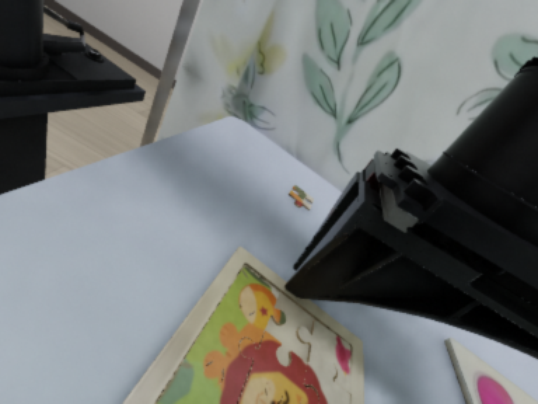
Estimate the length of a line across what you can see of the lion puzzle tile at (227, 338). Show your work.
Real size ≈ 4.6 cm
Opposite edges: (210, 385), (243, 298)
Apparent size = √((243 − 210)² + (385 − 298)²) = 93 px
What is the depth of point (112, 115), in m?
1.470
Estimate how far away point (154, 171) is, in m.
0.192
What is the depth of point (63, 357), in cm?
9.3
